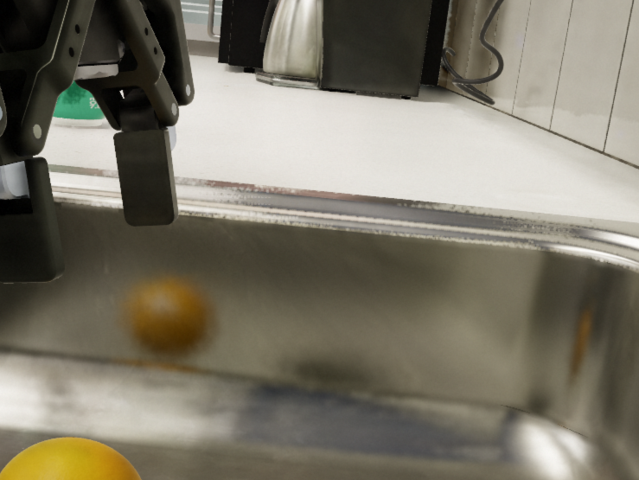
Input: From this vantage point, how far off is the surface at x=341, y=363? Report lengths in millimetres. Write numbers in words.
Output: four hundred eighty-two millimetres
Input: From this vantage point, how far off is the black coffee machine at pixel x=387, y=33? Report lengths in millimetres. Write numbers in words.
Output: one thousand three hundred ninety-five millimetres
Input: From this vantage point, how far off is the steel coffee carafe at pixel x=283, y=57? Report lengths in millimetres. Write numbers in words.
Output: one thousand four hundred forty-five millimetres
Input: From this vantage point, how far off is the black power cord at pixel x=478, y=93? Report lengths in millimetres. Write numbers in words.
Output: one thousand three hundred eleven millimetres
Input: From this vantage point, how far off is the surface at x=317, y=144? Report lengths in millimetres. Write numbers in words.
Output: seven hundred fifty millimetres
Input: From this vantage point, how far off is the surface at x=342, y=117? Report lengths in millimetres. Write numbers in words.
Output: one thousand twenty-three millimetres
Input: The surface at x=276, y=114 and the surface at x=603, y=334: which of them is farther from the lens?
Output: the surface at x=276, y=114
